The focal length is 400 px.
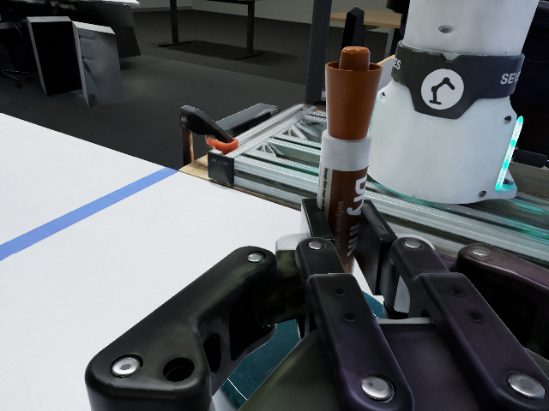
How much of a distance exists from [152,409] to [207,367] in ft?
0.038

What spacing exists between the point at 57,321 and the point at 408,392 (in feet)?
1.003

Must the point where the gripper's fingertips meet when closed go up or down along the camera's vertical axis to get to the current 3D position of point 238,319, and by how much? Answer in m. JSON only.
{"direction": "down", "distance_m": 0.028}

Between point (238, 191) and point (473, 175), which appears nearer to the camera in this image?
point (473, 175)

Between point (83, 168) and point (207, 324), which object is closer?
point (207, 324)

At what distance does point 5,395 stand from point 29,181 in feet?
1.024

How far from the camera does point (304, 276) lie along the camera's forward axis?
10.6 centimetres

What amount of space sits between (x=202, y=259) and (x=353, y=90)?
28.4cm

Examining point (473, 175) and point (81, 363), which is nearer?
point (81, 363)

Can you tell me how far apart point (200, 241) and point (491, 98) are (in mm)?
309

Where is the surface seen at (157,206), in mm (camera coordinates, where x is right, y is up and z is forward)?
(-133, -1, 457)

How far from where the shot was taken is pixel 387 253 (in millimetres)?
129

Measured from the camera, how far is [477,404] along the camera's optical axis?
0.072m

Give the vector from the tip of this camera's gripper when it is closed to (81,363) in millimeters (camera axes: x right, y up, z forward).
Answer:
(-156, -100, 105)

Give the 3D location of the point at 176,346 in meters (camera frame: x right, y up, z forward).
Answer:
(-0.020, -0.028, 0.081)

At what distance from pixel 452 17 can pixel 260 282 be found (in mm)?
340

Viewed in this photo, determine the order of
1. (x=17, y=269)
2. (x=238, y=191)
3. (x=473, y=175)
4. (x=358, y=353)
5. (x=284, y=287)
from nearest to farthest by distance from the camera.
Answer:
(x=358, y=353), (x=284, y=287), (x=17, y=269), (x=473, y=175), (x=238, y=191)

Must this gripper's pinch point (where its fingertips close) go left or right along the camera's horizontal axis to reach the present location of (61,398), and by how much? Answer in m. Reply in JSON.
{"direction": "left", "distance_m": 0.157}

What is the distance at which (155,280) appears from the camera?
350 millimetres

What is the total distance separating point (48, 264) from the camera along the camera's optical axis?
0.360m

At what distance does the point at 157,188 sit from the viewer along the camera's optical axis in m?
0.494

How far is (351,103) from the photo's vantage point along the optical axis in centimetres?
12.9

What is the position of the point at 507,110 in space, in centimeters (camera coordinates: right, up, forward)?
(22.5, 9.2, 39.0)

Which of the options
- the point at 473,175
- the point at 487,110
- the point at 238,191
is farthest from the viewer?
the point at 238,191

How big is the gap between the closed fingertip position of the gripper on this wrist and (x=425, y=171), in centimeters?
27.2

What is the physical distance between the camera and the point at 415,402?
2.86 inches

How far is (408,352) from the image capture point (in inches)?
3.31
